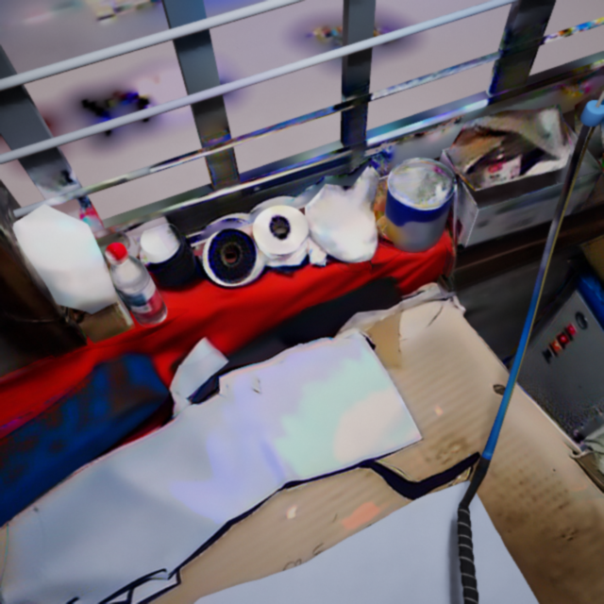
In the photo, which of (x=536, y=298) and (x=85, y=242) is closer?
(x=85, y=242)

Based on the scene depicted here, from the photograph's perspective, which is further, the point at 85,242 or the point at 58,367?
the point at 58,367

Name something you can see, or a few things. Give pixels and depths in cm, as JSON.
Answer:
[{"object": "long thin hose", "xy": [467, 555], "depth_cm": 87.3}, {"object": "white roll", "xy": [281, 237], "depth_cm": 108.8}, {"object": "long blue padded strip", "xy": [109, 420], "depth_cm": 106.0}, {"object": "dark grey cloth", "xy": [318, 323], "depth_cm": 119.7}]

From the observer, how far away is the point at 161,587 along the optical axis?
99.2cm

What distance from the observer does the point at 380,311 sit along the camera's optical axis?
1217mm

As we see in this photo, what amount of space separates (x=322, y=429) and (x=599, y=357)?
65.1cm

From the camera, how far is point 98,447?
1.063 meters

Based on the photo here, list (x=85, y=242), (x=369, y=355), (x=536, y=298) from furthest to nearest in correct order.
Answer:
1. (x=369, y=355)
2. (x=536, y=298)
3. (x=85, y=242)

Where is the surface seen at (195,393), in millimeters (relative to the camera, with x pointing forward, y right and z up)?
(1154, -208, -179)

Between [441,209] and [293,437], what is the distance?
488mm

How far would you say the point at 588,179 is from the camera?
3.468 feet

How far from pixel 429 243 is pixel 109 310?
0.587 meters

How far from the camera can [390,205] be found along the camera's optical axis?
1.049 m

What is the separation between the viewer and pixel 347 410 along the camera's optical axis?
1.116 metres

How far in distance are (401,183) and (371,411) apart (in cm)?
42.5

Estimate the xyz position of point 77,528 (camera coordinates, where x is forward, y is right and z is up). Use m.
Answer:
(1.030, -0.393, -0.396)

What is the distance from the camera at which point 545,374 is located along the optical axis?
5.037 feet

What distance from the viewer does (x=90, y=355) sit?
108.3 centimetres
